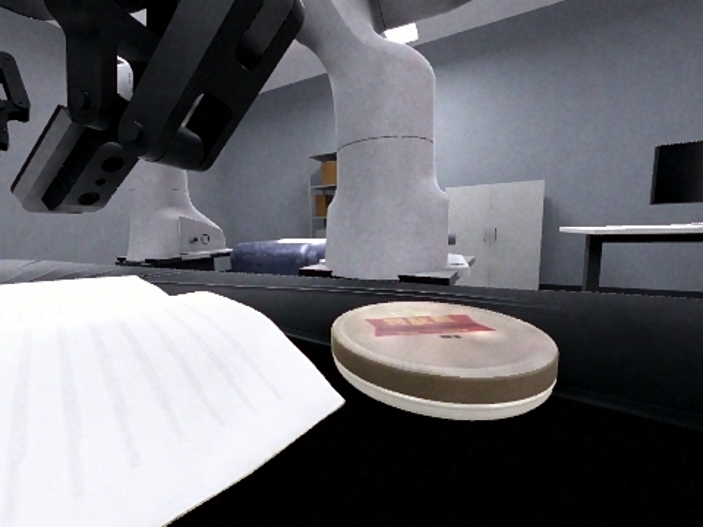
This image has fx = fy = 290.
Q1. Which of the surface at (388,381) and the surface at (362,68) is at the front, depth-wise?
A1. the surface at (388,381)

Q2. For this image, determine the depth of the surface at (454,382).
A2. 79 mm

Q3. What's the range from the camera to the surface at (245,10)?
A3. 64 mm

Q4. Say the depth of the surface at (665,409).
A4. 92 mm

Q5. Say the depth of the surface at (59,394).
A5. 60 mm

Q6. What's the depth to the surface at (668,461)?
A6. 72 mm

